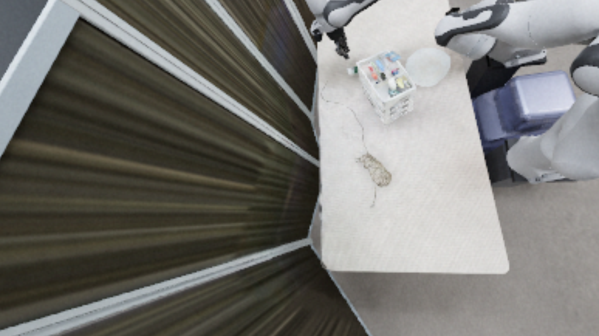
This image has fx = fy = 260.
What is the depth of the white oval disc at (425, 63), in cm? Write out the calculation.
Actual span ≈ 18.6 cm
Edges: (414, 52), (440, 79)
Span in the image = √((440 - 414)² + (79 - 52)²) = 37 px
Depth = focal length · actual span / span in the image = 260 · 18.6 / 37 = 130.7 cm
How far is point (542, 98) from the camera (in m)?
1.035
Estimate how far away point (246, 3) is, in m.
1.142
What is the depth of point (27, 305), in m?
0.414
